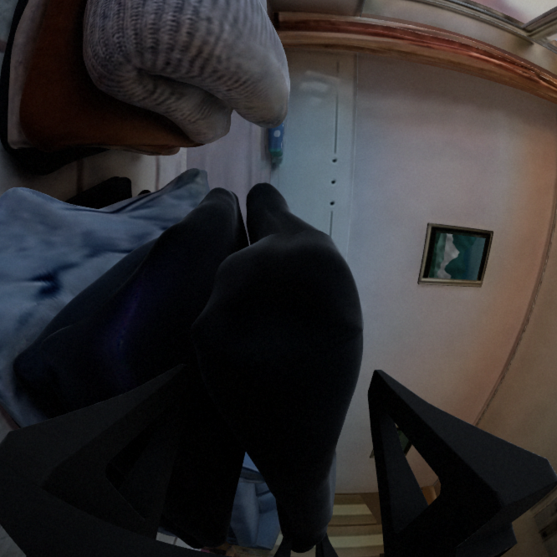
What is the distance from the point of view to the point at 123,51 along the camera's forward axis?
9.6 centimetres

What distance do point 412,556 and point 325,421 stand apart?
5.1 cm

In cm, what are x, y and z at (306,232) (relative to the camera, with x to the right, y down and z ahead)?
(1.2, -2.0, 12.4)

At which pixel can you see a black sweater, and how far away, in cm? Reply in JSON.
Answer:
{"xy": [306, 375], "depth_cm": 5.9}

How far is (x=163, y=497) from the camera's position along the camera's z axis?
76 mm

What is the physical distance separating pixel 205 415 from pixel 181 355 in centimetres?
6.0

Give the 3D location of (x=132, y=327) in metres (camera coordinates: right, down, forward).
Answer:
(-0.058, 0.020, 0.103)

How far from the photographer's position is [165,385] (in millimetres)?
85

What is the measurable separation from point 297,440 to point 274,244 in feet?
0.224

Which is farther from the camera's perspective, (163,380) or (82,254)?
(82,254)

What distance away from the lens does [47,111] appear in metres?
0.111

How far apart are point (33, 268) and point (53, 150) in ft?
0.321

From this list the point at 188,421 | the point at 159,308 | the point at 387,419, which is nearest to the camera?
the point at 387,419

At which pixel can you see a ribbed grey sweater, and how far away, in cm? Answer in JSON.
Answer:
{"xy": [178, 37], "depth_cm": 10.1}

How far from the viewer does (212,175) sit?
673mm

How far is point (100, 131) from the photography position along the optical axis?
153 mm

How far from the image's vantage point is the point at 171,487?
11.8 cm

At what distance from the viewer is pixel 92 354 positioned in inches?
3.37

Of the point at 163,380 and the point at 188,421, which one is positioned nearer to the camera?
the point at 163,380
